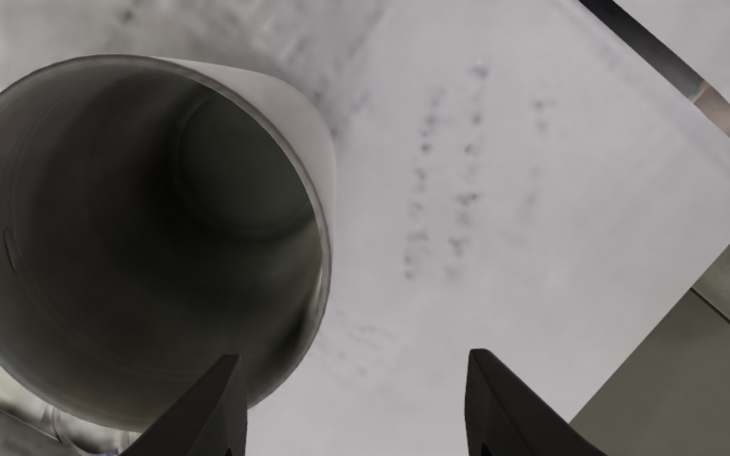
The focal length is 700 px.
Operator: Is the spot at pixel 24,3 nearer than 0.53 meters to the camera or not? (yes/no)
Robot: yes
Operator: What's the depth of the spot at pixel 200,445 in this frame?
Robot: Depth: 84 millimeters.
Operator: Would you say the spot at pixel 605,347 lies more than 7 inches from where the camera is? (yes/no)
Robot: yes
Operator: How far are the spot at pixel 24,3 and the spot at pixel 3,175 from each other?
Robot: Just about 103 millimeters.
